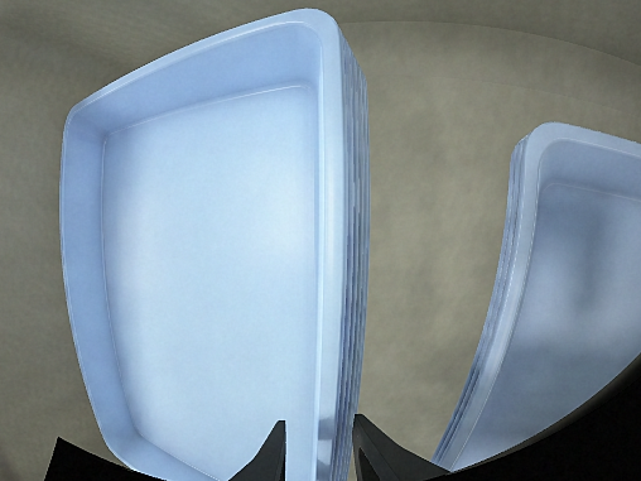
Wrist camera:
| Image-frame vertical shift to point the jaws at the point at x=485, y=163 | up |
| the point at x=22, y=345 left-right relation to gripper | left |
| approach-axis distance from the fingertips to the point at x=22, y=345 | 4.7 cm |
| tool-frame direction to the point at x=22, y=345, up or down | down |
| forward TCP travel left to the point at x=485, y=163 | 4.0 cm |
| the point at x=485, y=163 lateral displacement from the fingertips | right by 8.7 cm |
